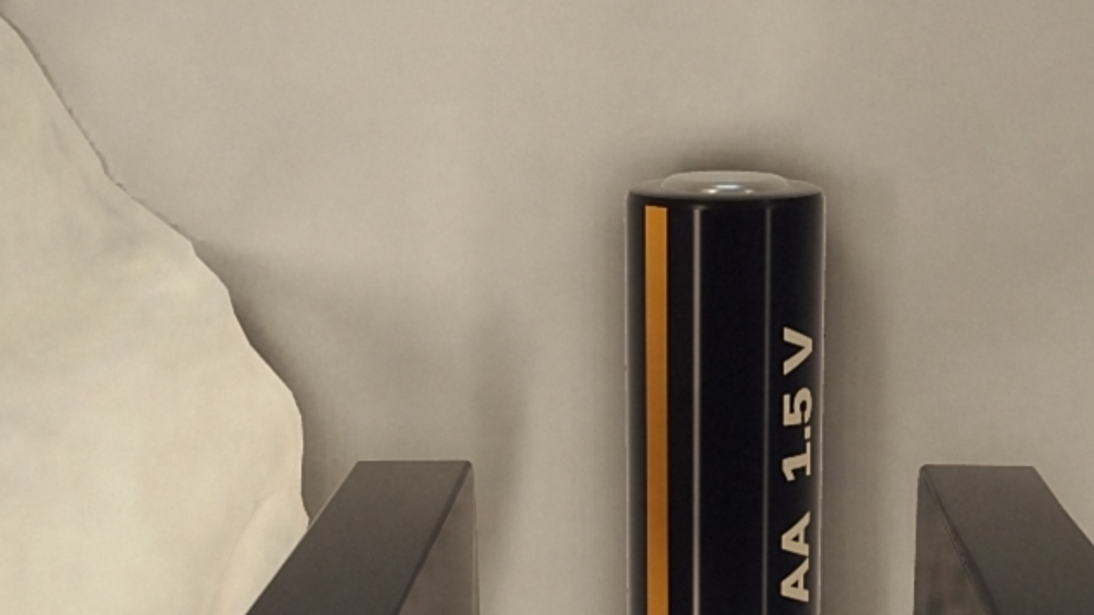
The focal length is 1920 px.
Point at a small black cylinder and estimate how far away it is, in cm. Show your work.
Position in the image: (708, 446)
Edge pixels: (626, 503), (820, 503)
Apparent size = 820 - 626 = 194 px
Real size: about 1.4 cm
Depth = focal length * real size / apparent size = 1920 * 1.4 / 194 = 13.9 cm
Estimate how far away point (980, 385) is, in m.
0.151
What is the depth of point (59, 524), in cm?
14.3
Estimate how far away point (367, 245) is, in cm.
14.8
